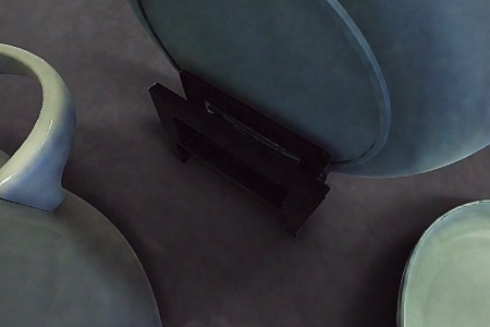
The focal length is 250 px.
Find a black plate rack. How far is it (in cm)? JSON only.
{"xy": [230, 158], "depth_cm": 17.1}
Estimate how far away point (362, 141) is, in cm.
10.2
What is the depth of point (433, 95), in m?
0.065
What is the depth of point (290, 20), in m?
0.071
